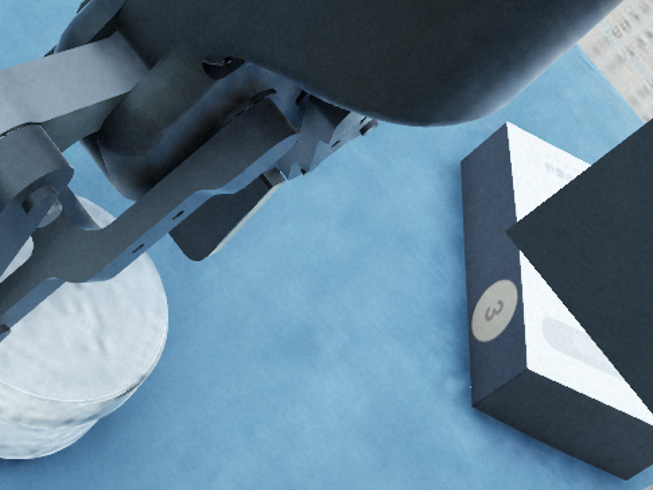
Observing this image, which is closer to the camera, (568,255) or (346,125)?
(568,255)

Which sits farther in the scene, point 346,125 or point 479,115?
point 346,125

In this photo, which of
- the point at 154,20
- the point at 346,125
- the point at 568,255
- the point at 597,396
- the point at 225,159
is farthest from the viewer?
the point at 597,396

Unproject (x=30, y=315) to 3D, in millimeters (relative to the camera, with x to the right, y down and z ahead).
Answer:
(-68, 16, 247)

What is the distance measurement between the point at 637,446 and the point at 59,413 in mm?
213

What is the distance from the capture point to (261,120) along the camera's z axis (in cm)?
17.6

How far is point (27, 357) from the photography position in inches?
9.46

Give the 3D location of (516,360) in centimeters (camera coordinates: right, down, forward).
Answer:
(6.0, 3.7, 35.5)

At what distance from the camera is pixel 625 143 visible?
11.0cm

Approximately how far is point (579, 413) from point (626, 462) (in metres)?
0.033

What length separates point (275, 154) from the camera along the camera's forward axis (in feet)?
0.593

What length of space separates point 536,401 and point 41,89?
0.251m

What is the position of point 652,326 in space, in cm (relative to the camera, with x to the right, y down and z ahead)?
(3.3, 0.8, 11.6)

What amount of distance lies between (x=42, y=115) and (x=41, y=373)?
0.112 metres

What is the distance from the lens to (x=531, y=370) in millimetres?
348

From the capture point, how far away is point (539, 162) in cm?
41.4

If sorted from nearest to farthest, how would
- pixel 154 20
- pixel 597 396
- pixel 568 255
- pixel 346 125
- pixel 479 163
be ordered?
1. pixel 568 255
2. pixel 154 20
3. pixel 346 125
4. pixel 597 396
5. pixel 479 163

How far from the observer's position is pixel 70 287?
25.7 cm

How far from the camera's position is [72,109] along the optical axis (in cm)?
14.6

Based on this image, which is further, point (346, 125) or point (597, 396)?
point (597, 396)

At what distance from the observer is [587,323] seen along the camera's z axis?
0.120 metres

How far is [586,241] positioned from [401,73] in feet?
0.133
